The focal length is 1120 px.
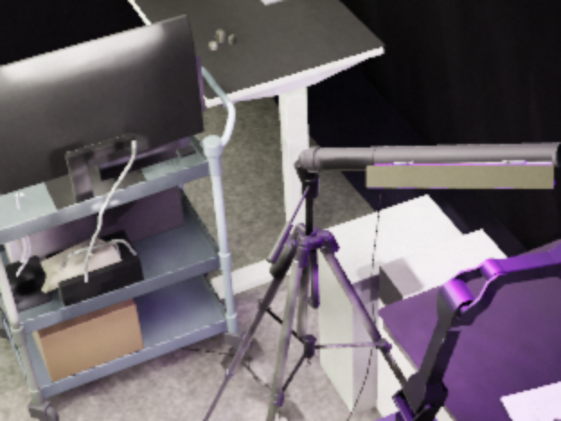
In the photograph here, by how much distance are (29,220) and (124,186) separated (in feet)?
0.937

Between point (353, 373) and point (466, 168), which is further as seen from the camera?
point (353, 373)

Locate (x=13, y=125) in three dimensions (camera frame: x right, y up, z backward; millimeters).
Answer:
(-669, 214, -2808)

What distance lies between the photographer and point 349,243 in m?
3.134

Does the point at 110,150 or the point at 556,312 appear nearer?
the point at 556,312

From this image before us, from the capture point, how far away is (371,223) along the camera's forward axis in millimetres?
3193

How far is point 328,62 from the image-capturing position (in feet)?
11.064

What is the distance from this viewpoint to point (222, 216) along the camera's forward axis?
3.235m

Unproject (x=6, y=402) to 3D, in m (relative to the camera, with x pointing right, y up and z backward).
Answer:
(-0.857, -0.598, -3.491)

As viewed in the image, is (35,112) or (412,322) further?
(35,112)

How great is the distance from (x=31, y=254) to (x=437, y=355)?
1562mm

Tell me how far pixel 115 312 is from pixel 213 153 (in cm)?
62.3

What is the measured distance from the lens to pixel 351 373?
10.722ft

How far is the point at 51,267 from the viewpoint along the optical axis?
3.209m

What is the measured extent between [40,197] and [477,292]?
1.237 metres

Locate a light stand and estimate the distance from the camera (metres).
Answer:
(463, 159), 1.957 metres

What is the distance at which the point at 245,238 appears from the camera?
157.97 inches

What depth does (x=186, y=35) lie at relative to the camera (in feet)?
9.458
